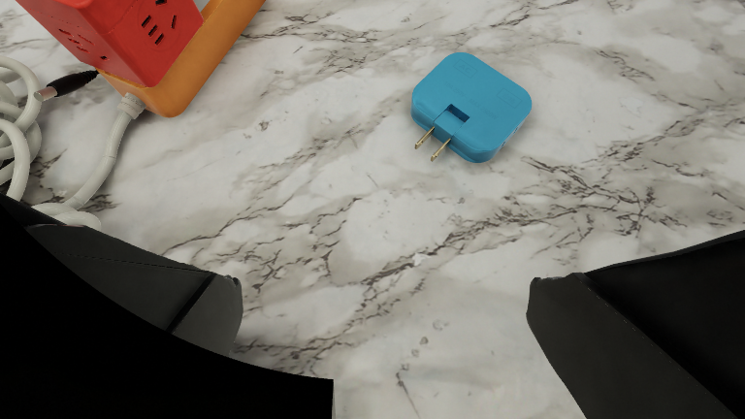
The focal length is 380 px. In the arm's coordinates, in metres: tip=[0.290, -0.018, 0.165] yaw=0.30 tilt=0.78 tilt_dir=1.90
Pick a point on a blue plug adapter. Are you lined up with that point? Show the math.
Blue plug adapter: pixel (472, 108)
Going straight down, the gripper lands at: (388, 308)
Offset right in the picture ≈ 0.053 m
Offset up in the picture ≈ 0.119 m
Picture right, in the arm's axes = (cos(yaw), sin(yaw)) = (cos(0.30), sin(0.30)) = (0.955, 0.296)
Picture up, in the arm's axes = (-sin(yaw), cos(yaw)) = (-0.296, 0.955)
Move = offset right × picture right + offset up × picture up = 0.053 × (0.955, 0.296) + 0.119 × (-0.296, 0.955) = (0.015, 0.129) m
Target = tip + move = (0.290, -0.018) + (0.015, 0.129) = (0.305, 0.111) m
Distance to move = √(0.015² + 0.129²) = 0.130 m
Lined up (within 0.02 m)? 0.130 ≥ 0.02, so no
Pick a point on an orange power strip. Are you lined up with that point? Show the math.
Orange power strip: pixel (193, 77)
Going straight down, the gripper lands at: (388, 308)
Offset right in the picture ≈ -0.128 m
Offset up in the picture ≈ 0.149 m
Picture right, in the arm's axes = (cos(yaw), sin(yaw)) = (cos(0.30), sin(0.30)) = (0.955, 0.296)
Picture up, in the arm's axes = (-sin(yaw), cos(yaw)) = (-0.296, 0.955)
Move = offset right × picture right + offset up × picture up = -0.128 × (0.955, 0.296) + 0.149 × (-0.296, 0.955) = (-0.166, 0.104) m
Target = tip + move = (0.290, -0.018) + (-0.166, 0.104) = (0.124, 0.086) m
Distance to move = √((-0.166)² + 0.104²) = 0.196 m
Lined up (within 0.02 m)? 0.196 ≥ 0.02, so no
